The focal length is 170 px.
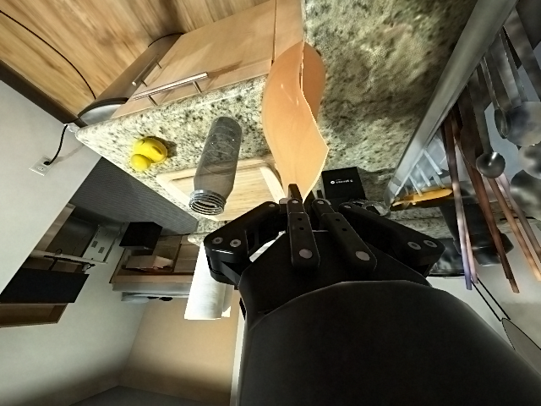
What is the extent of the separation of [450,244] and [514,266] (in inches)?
7.66

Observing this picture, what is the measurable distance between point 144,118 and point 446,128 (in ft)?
1.82

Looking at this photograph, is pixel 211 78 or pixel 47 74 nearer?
pixel 211 78

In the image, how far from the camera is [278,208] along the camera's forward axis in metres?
0.12

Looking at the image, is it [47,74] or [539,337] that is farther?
[47,74]

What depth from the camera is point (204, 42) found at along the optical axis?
24.76 inches

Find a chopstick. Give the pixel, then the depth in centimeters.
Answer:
[449,141], 24.8 centimeters

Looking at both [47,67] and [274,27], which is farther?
[47,67]

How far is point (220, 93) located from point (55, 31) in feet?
4.46

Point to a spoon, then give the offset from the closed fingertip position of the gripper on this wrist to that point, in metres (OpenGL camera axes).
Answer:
(531, 136), offset (0.238, 0.057, 0.001)

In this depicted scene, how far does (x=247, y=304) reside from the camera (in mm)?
64

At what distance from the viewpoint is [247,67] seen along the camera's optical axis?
1.320 feet

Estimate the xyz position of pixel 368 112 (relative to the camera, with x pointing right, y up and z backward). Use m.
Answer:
(0.197, 0.180, -0.336)

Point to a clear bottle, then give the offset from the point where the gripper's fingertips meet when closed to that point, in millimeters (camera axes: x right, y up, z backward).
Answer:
(213, 189), offset (-119, 12, -95)

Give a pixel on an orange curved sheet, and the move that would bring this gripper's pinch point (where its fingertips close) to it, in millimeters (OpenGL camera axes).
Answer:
(281,130), offset (-18, 51, 31)

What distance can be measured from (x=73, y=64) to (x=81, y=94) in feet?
0.67

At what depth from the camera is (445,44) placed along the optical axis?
0.24 metres

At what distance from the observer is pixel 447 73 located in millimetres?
233

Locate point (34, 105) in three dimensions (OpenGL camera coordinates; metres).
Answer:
(-1.558, 0.644, -1.107)

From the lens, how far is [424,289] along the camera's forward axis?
0.129 ft

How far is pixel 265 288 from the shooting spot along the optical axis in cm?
6.6
